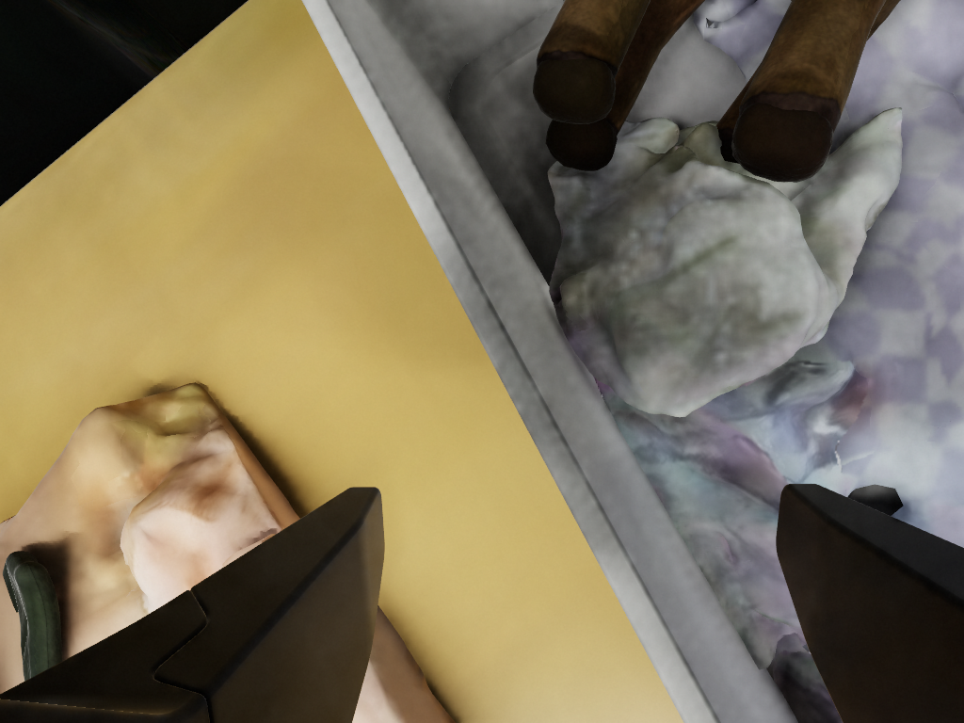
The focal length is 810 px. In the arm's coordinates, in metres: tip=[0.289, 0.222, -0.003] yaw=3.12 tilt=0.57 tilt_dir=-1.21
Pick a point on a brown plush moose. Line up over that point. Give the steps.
Brown plush moose: at (792, 72)
Where the gripper would land: (611, 521)
Offset right in the picture ≈ 0.047 m
Offset up in the picture ≈ 0.123 m
Picture right, in the arm's axes = (cos(yaw), sin(yaw)) = (cos(3.12), sin(3.12)) = (-1.000, 0.022)
Picture up, in the arm's axes = (-sin(yaw), cos(yaw)) = (-0.022, -1.000)
Move = offset right · picture right + offset up · picture up = 0.047 · (-1.000, 0.022) + 0.123 · (-0.022, -1.000) = (-0.050, -0.122) m
Goal = tip + move = (0.289, 0.222) + (-0.050, -0.122) = (0.239, 0.100) m
Distance to move = √((-0.050)² + (-0.122)²) = 0.132 m
Lined up before the move (within 0.02 m)? 0.132 ≥ 0.02, so no
